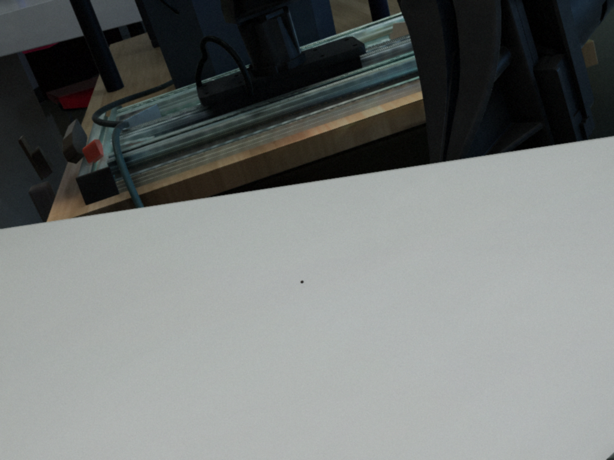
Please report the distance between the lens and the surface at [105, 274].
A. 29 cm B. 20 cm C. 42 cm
A
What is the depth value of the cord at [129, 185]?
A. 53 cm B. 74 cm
B
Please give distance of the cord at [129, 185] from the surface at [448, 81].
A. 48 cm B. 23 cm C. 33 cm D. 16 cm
A
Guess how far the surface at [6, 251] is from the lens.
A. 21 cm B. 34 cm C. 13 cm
B
